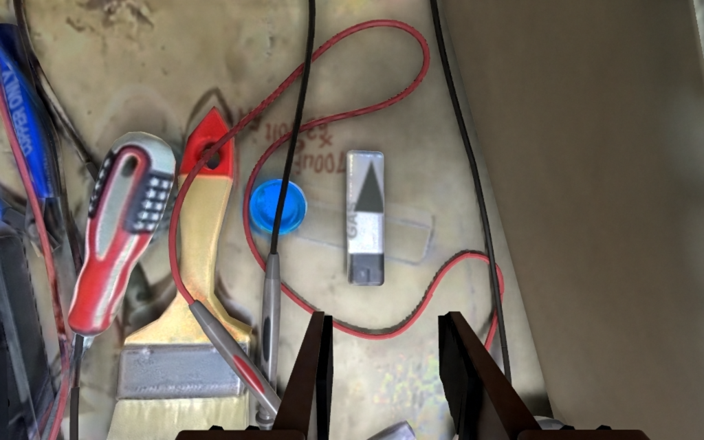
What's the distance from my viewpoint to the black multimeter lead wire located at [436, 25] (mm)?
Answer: roughly 206 millimetres
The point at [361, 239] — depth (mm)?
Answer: roughly 216 millimetres
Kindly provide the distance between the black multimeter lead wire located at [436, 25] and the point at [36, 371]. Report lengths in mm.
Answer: roughly 306 millimetres
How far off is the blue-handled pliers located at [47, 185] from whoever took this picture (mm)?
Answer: roughly 212 millimetres
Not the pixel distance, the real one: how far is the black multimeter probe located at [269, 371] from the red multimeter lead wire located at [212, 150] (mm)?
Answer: roughly 131 millimetres
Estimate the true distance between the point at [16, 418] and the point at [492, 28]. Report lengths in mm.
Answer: roughly 343 millimetres
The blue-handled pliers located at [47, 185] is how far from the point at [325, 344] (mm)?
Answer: roughly 192 millimetres
